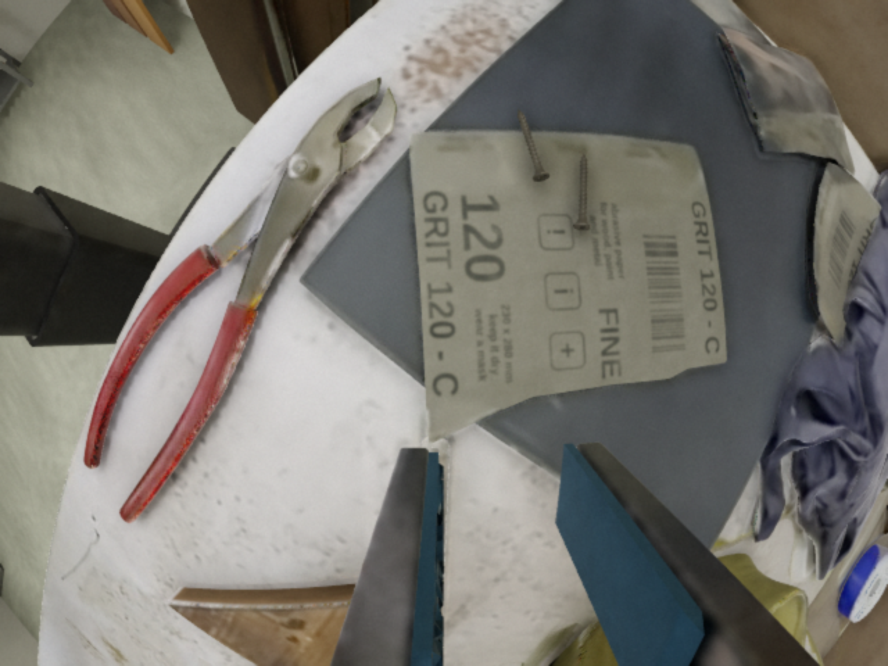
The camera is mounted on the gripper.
Estimate depth: the red handled pliers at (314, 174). Give it in millimetres.
Answer: 160 millimetres.
Which is nearer to the fingertips of the gripper, the screw at (541, 176) or the spot at (527, 350)?
Answer: The spot at (527, 350).
Along the gripper's forward direction, how far do the fingertips have left to the loose screw at (582, 211) in millimetres?
Answer: 89 millimetres.
Could you work out how far sideways the hand has to go to line up with the worn sandpaper at (783, 86) in millimetres?
Answer: Right 201 millimetres.
What's the planar correction from the current tool axis to the red handled pliers in millimetres?
Answer: Left 68 millimetres / up 92 millimetres.
How much distance separates the camera from the worn sandpaper at (783, 86) in millimetres?
Answer: 160 millimetres.
